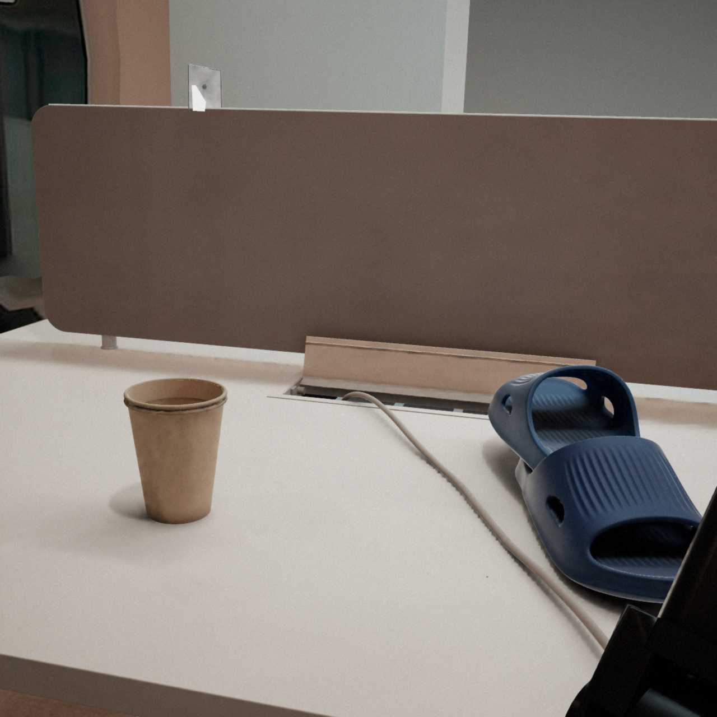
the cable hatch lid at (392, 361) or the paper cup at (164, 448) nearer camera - the paper cup
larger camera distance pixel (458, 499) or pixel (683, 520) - pixel (458, 499)
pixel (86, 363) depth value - 1.147 m
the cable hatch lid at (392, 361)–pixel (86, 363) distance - 0.420 m
